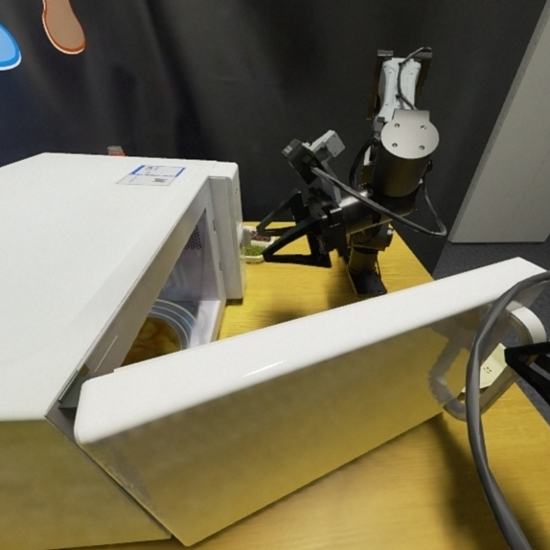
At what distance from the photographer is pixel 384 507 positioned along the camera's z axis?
272 millimetres

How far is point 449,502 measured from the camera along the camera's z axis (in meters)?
0.269

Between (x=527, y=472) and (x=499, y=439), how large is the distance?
4.0cm

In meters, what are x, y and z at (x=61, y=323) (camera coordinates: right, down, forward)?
(-0.117, 0.028, 0.166)

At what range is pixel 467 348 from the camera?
0.737 ft

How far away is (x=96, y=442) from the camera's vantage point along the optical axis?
120mm

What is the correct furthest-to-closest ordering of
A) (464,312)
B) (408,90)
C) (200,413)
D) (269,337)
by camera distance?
(408,90) → (464,312) → (269,337) → (200,413)

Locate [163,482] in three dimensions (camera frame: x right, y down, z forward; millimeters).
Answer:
(-63, 122, 161)

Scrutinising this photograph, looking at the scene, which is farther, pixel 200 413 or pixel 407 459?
pixel 407 459

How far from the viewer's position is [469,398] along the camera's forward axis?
103 millimetres

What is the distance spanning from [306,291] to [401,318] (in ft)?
1.367

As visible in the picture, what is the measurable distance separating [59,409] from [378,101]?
0.631 m

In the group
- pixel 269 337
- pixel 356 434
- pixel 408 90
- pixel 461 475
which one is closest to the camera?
pixel 269 337

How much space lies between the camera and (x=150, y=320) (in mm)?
369

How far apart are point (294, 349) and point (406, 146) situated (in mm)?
235

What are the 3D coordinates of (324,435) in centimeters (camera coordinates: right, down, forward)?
(4.4, 13.5, 21.5)

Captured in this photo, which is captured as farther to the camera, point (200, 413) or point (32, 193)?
point (32, 193)

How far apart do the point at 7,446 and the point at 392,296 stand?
0.225 m

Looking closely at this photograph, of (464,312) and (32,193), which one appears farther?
(32,193)

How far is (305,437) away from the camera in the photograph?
0.663ft

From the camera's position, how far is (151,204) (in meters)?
0.307

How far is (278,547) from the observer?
0.256m

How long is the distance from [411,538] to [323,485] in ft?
0.327
